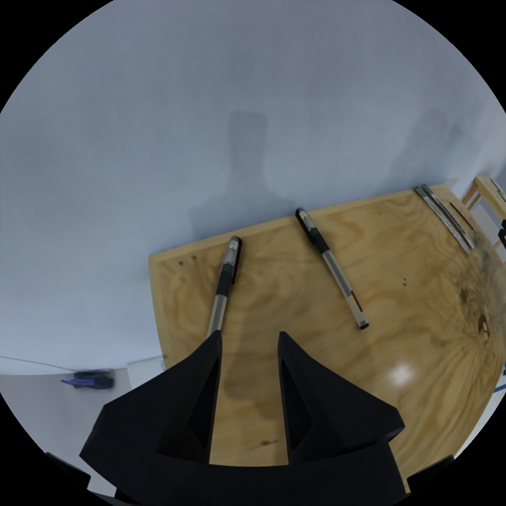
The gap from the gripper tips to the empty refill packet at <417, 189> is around 0.416 m.
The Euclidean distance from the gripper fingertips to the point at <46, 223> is 0.190 m.
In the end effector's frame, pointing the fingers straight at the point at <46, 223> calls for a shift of 0.175 m left and 0.069 m up.
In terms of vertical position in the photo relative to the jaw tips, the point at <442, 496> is further down.
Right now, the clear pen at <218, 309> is 0.058 m from the gripper tips.
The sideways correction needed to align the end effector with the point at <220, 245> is 0.031 m left.
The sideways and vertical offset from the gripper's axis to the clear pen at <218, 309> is 0.026 m left and 0.015 m down.
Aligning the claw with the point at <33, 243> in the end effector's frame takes 0.207 m left and 0.053 m up.
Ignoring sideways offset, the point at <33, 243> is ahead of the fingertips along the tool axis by 0.023 m.
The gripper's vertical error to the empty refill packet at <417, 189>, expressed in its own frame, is 0.104 m up.
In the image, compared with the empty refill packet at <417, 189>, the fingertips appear lower.
